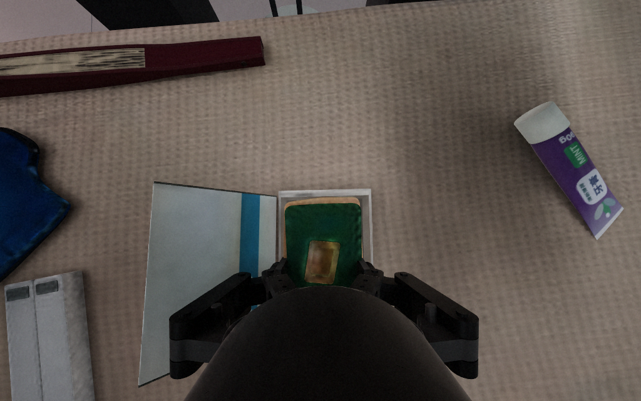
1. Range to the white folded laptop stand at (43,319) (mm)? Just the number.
211
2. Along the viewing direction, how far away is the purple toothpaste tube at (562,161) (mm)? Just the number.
219
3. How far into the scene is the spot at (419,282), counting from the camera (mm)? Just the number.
129
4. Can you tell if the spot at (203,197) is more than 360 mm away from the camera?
no
